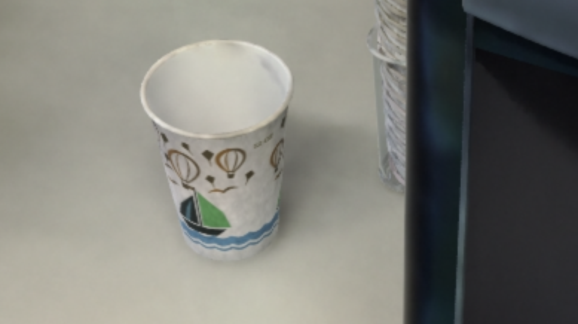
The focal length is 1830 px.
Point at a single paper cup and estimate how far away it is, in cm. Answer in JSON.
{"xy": [199, 140], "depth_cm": 103.9}
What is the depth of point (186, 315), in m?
1.092
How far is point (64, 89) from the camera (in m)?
1.252
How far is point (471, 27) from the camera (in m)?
0.747
